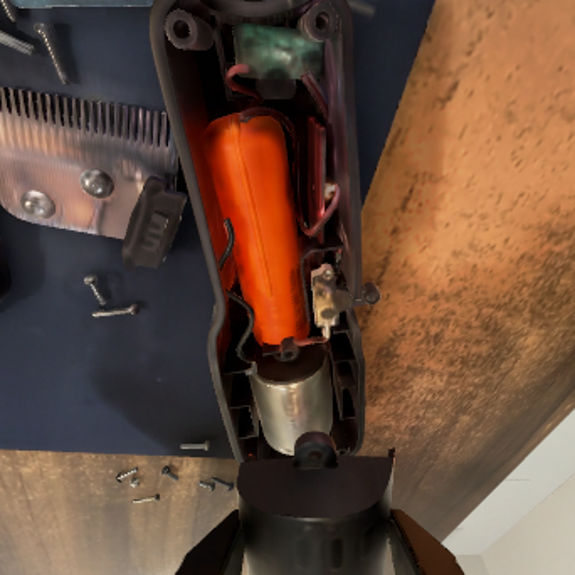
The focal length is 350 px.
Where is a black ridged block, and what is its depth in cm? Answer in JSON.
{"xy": [165, 216], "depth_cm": 9.7}
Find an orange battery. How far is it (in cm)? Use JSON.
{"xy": [246, 177], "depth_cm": 7.6}
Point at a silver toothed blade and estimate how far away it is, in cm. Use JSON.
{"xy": [26, 163], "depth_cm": 9.2}
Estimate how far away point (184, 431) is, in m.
0.16
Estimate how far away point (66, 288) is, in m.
0.12
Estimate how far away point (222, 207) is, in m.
0.09
